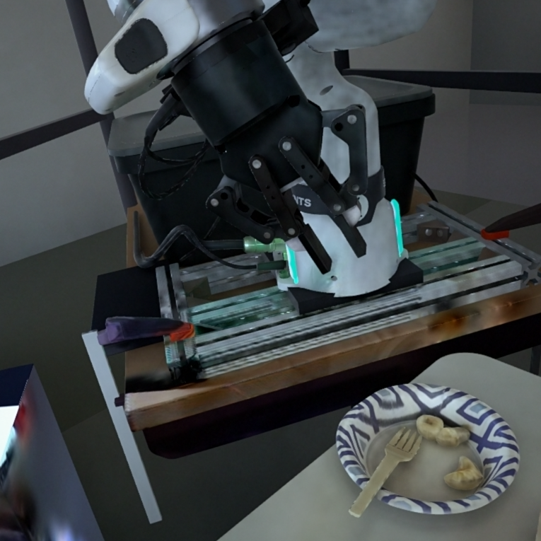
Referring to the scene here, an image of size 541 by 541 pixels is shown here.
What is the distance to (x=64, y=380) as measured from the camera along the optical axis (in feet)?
6.28

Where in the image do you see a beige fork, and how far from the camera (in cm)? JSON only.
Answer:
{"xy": [378, 477], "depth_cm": 40.5}

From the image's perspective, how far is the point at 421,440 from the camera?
1.571 feet

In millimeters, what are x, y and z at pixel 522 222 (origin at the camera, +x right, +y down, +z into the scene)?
(364, -69, 726)

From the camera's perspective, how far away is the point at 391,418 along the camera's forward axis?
1.638 feet

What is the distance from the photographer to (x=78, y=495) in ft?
2.96

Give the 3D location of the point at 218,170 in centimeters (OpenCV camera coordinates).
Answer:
(-8.5, -16.2, 81.8)

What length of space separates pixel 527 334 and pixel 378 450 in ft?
1.12

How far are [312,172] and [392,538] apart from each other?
29.2cm

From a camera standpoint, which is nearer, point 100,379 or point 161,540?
point 100,379

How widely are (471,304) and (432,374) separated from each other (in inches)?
5.59

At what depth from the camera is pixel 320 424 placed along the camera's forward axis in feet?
5.00

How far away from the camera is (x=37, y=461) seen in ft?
2.47

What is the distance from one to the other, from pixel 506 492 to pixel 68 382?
1.78 meters

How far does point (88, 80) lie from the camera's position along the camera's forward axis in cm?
30.5

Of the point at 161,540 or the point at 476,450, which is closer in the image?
the point at 476,450

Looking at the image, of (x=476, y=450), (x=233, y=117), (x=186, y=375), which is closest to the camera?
(x=233, y=117)

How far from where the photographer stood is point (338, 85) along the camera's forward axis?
1.859ft
